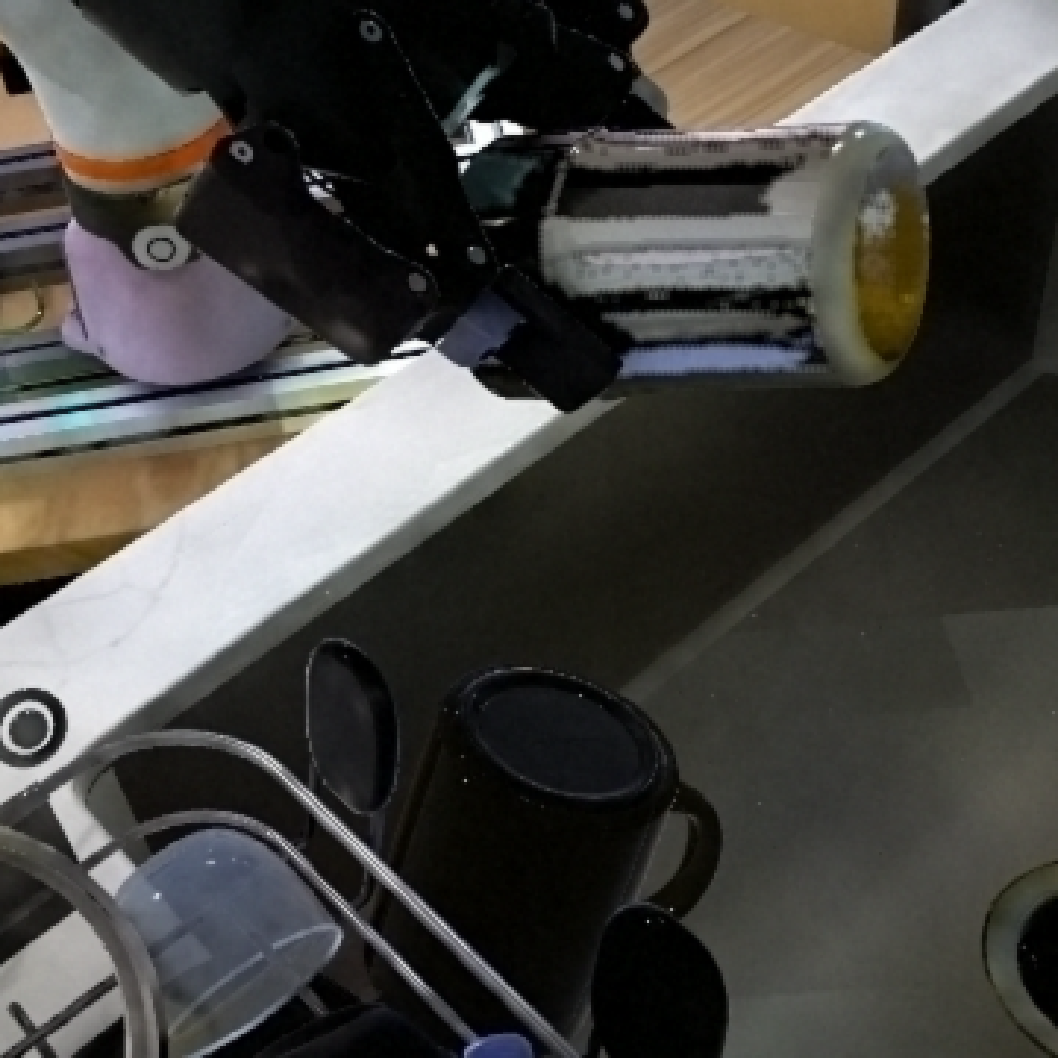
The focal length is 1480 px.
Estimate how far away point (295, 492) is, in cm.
67.4
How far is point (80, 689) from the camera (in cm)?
61.2
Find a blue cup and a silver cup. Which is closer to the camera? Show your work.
Blue cup: pixel (230, 915), depth ~ 40.5 cm
Silver cup: pixel (668, 260), depth ~ 32.7 cm
Compare the depths: 32.7 < 40.5
Closer to the camera: silver cup
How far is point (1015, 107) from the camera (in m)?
0.806
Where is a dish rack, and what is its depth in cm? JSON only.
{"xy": [656, 977], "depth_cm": 34.8}
